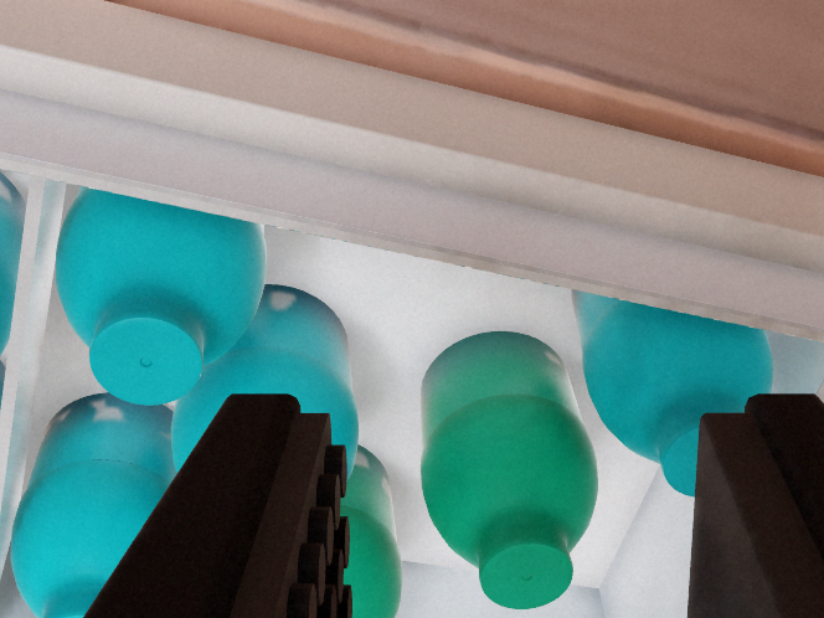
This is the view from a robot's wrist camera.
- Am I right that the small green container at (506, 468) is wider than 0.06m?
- no
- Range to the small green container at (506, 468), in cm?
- 18cm
